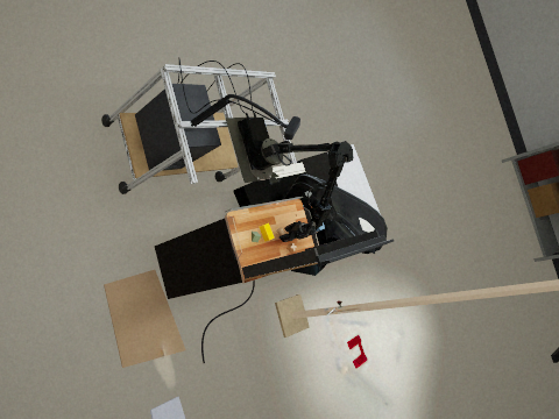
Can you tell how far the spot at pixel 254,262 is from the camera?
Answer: Roughly 5.7 ft.
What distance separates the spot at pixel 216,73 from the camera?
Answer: 6.1 ft.
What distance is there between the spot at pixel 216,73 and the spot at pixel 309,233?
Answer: Around 2.3 ft.
